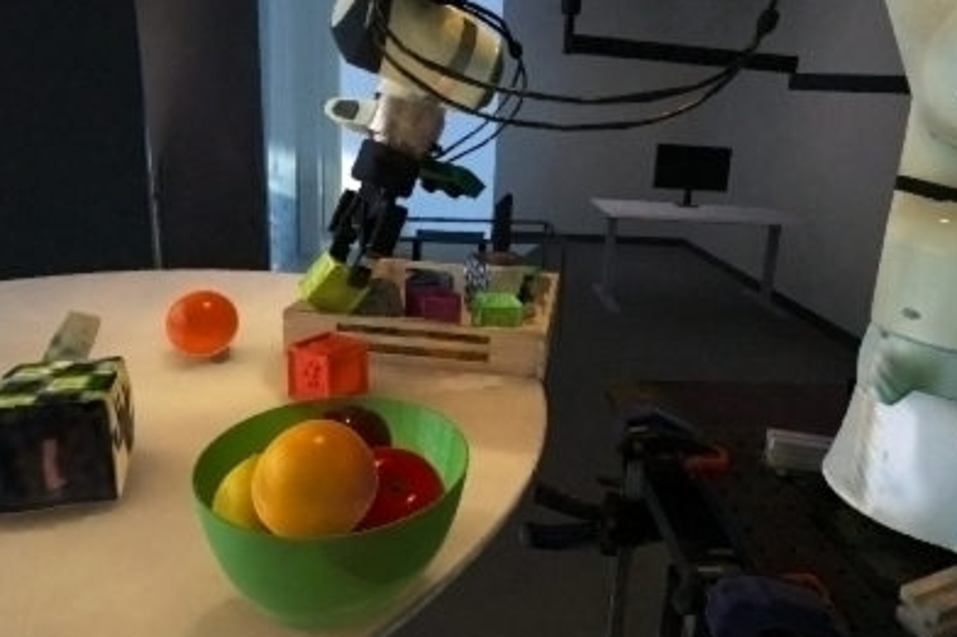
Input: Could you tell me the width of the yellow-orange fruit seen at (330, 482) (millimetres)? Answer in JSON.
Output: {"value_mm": 58}
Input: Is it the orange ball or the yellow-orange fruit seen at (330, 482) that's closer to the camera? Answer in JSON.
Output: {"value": "yellow-orange fruit"}
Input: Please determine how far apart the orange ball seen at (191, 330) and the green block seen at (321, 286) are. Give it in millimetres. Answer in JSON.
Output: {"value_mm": 136}
